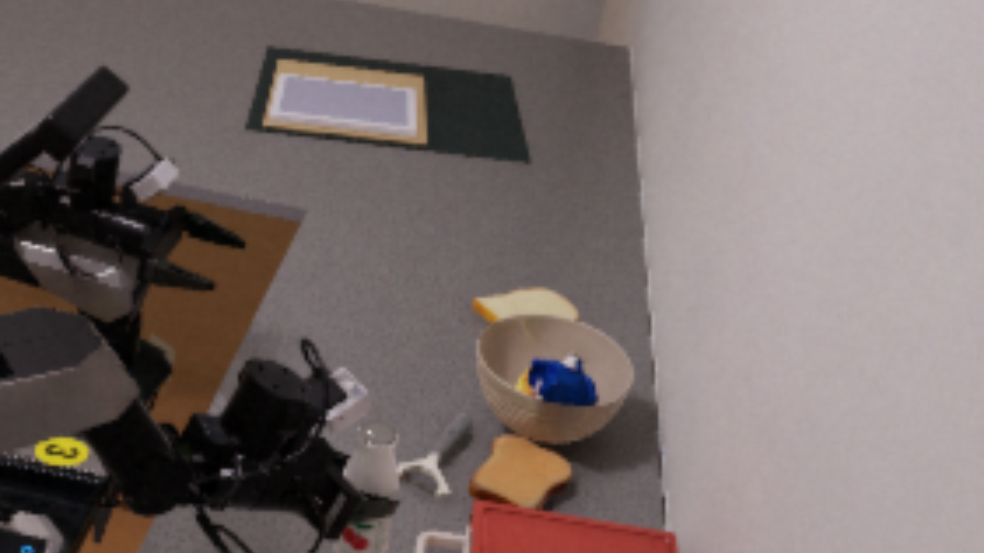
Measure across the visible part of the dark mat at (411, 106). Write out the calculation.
Physical size ≈ 52.1 cm
Endpoints: (256, 88), (521, 119)
Size in the image = sqrt((521 - 256)^2 + (119 - 88)^2) = 267 px
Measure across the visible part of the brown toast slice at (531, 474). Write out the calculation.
Physical size ≈ 10.0 cm
Endpoints: (484, 465), (570, 482)
Size in the image = sqrt((570 - 484)^2 + (482 - 465)^2) = 88 px
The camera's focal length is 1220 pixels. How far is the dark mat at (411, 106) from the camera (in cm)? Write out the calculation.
Distance = focal length * physical size / size in the image = 1220 * 52.1 / 267 = 238.1 cm
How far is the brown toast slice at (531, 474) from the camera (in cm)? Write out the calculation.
Distance = focal length * physical size / size in the image = 1220 * 10.0 / 88 = 138.6 cm
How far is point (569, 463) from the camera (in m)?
1.424
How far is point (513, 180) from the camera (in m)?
2.149
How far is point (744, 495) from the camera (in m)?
1.072
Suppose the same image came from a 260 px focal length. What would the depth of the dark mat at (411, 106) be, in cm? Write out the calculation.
Distance = focal length * physical size / size in the image = 260 * 52.1 / 267 = 50.7 cm
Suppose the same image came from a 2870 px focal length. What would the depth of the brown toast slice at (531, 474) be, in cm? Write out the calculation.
Distance = focal length * physical size / size in the image = 2870 * 10.0 / 88 = 326.1 cm
